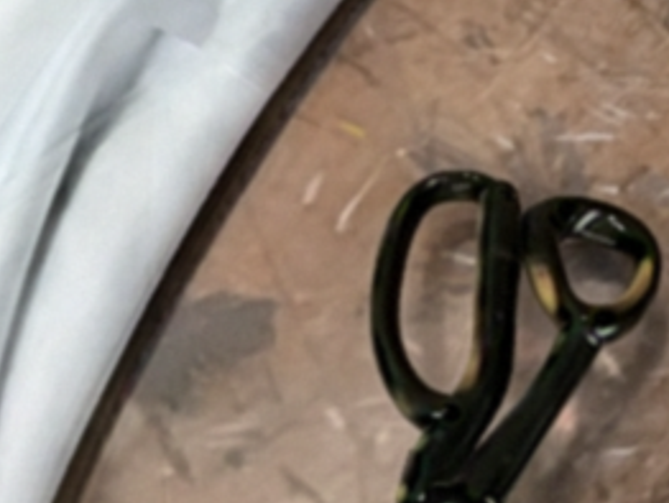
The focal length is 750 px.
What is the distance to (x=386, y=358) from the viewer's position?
0.191 metres

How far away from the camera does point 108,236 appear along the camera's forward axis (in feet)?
0.913

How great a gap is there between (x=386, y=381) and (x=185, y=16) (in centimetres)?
17.7

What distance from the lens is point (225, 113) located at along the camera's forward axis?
0.920 ft

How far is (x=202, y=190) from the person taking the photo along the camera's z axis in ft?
0.919

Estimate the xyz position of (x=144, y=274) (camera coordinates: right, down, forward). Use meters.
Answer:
(-0.072, 0.008, 0.278)

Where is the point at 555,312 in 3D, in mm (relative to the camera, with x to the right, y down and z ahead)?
(59, 16, 194)

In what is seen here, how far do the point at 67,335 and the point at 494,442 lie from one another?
176mm

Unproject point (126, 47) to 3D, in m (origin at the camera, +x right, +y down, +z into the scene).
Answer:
(-0.086, -0.083, 0.290)

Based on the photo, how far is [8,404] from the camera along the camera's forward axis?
270 millimetres

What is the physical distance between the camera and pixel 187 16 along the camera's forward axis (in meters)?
0.288

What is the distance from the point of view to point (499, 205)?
219 mm

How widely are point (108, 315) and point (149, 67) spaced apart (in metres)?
0.096

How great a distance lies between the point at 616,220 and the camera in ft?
0.692

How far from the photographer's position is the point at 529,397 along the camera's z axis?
0.580 ft
